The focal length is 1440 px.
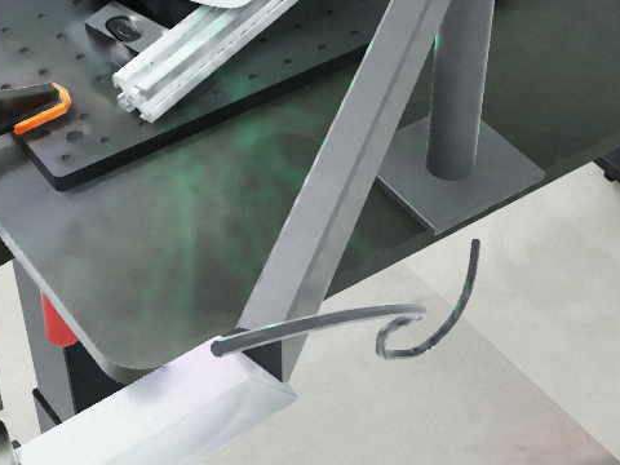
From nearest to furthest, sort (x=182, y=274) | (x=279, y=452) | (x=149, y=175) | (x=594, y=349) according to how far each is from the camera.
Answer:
(x=182, y=274) → (x=149, y=175) → (x=279, y=452) → (x=594, y=349)

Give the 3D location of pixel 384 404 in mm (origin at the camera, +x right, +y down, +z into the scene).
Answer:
(91, 212, 1770)

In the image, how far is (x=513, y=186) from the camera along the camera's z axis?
0.805m

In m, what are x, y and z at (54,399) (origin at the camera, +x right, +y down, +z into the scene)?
(-0.205, 0.135, 1.149)

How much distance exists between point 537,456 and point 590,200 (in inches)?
17.72

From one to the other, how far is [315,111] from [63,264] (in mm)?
186

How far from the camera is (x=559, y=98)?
86.8 cm

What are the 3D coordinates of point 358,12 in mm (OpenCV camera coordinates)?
(31, -139, 907)

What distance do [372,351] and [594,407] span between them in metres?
0.283

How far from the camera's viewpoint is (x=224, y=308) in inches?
29.40

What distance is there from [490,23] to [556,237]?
1260 mm

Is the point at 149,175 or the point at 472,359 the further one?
the point at 472,359

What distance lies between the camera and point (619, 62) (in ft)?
2.930

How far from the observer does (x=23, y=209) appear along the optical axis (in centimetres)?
79.7

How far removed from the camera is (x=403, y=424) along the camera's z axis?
5.741 ft

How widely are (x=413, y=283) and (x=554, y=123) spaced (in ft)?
3.497

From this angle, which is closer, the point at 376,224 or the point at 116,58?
the point at 376,224

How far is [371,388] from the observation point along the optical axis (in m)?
1.788

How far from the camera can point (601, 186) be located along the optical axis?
6.693 feet

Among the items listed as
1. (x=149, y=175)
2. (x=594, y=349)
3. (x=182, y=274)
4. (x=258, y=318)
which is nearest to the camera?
(x=258, y=318)

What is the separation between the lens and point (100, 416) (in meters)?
0.445

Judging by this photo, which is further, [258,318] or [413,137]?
[413,137]

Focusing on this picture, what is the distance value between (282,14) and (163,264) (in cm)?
21.4
